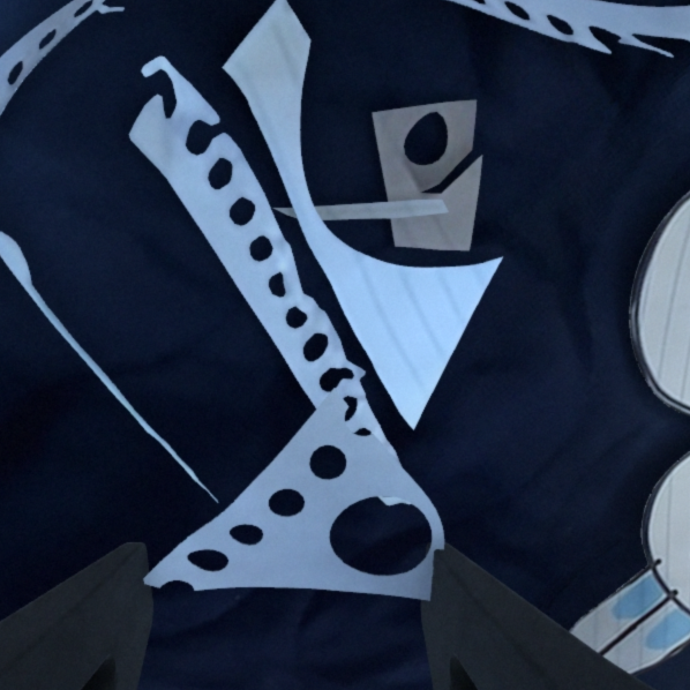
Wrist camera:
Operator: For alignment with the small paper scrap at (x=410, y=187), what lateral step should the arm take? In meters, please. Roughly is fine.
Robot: right: 0.03
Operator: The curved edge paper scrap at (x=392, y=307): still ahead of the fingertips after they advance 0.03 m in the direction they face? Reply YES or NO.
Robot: YES
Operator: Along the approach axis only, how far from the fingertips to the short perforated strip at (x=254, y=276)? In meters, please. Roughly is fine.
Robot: 0.05
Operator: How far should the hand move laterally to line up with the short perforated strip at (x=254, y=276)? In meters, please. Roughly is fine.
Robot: left: 0.01
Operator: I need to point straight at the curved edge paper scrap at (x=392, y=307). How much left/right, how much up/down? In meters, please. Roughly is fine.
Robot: right: 0.02, then up: 0.03
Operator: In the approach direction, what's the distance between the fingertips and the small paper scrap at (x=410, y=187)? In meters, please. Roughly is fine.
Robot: 0.06
